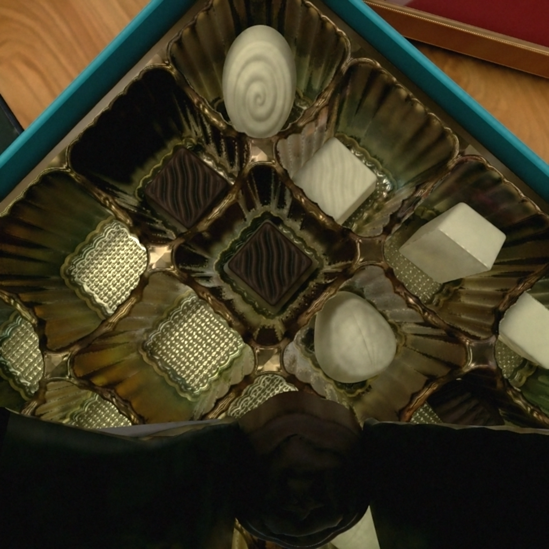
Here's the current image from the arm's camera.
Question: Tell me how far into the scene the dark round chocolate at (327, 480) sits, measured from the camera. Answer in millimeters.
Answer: about 69 mm

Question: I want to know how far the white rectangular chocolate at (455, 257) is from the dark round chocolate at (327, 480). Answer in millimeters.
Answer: about 97 mm

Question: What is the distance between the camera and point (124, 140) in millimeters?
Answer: about 137 mm

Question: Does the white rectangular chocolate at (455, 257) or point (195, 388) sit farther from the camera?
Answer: point (195, 388)

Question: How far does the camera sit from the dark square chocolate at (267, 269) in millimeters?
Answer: about 149 mm

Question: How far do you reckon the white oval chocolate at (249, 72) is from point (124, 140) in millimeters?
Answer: about 48 mm

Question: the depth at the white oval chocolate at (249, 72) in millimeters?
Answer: about 138 mm

